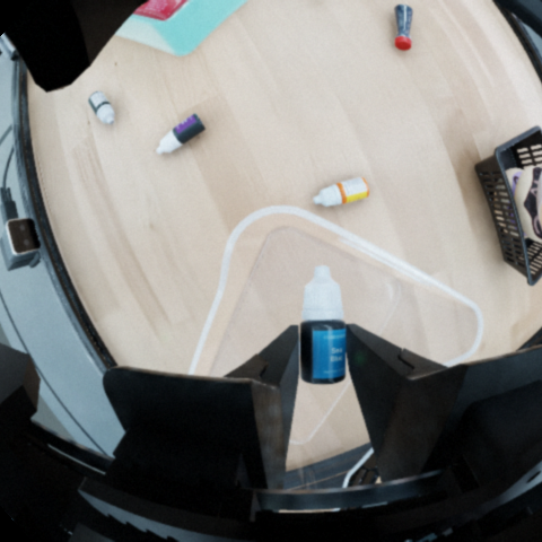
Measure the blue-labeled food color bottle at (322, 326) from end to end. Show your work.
Physical size ~ 4.7 cm
Endpoints: (322, 265), (322, 385)
Size in pixels = 385 - 265 = 120 px
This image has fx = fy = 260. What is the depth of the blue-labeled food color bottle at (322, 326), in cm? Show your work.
Distance from the camera = focal length * physical size / size in pixels = 260 * 4.7 / 120 = 10.2 cm
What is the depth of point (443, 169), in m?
0.22
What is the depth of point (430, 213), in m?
0.23
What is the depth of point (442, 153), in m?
0.22
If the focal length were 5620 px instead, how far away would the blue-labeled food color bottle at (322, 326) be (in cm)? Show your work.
Distance from the camera = focal length * physical size / size in pixels = 5620 * 4.7 / 120 = 220.1 cm
